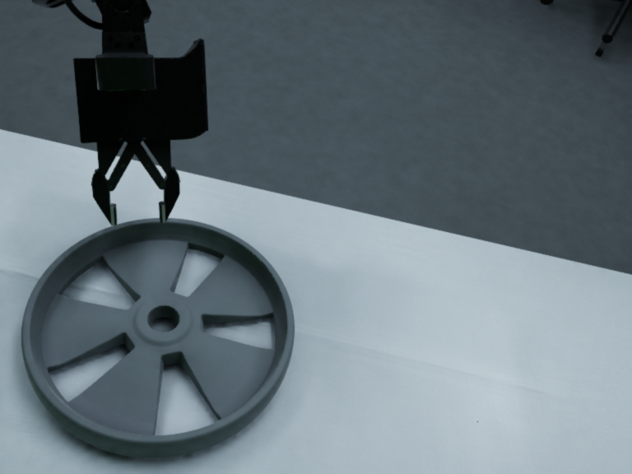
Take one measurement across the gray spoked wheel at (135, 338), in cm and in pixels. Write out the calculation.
Actual span ≈ 28.4 cm
Endpoints: (21, 338), (294, 338)
Span in pixels = 294 − 21 = 273 px
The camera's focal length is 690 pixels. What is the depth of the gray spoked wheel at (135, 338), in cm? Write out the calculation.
Depth = focal length × actual span ÷ span in pixels = 690 × 28.4 ÷ 273 = 71.8 cm
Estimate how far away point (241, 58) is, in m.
2.324
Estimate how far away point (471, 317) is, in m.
0.866
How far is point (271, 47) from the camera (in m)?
2.390
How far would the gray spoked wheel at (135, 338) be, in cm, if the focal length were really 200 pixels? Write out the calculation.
Depth = focal length × actual span ÷ span in pixels = 200 × 28.4 ÷ 273 = 20.8 cm
